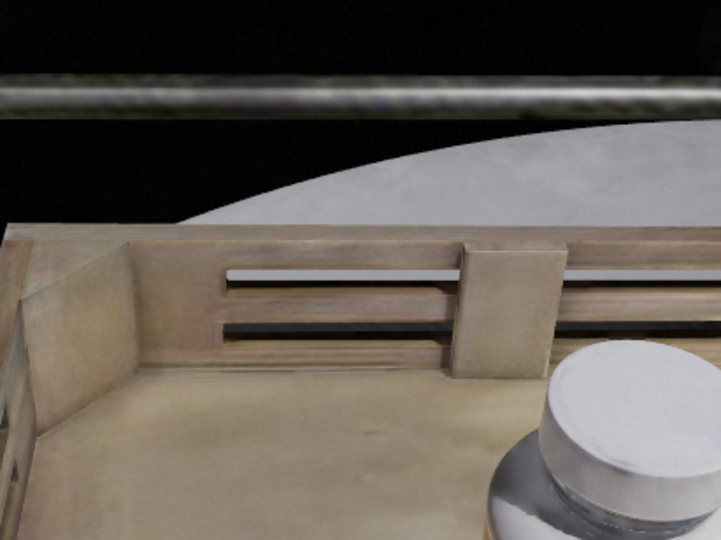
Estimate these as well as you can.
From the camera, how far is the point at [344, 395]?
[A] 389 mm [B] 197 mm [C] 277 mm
A
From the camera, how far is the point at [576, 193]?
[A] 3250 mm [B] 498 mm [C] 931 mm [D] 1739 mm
B
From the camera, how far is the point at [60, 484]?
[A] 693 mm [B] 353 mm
B
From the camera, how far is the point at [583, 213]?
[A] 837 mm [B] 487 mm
B
